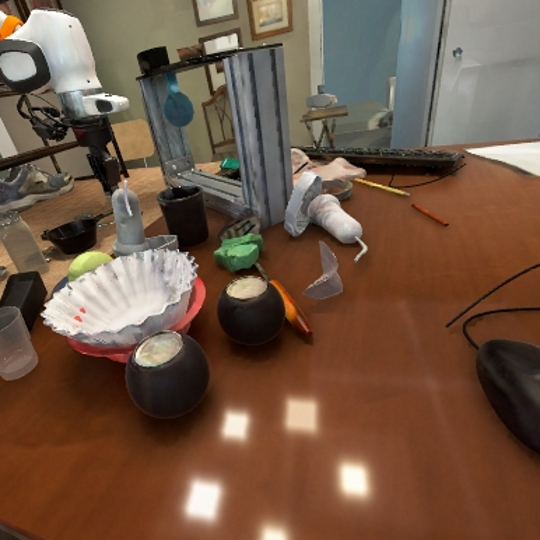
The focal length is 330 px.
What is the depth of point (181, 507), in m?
0.21
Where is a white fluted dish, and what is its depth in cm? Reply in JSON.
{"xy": [125, 315], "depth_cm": 37.9}
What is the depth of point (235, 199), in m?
0.60
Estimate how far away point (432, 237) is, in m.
0.46
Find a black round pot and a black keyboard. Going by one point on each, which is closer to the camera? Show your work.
Black round pot: pixel (269, 314), depth ≈ 30.5 cm
Black keyboard: pixel (448, 158), depth ≈ 65.4 cm
Comparison: 30.5 < 65.4
Closer: black round pot
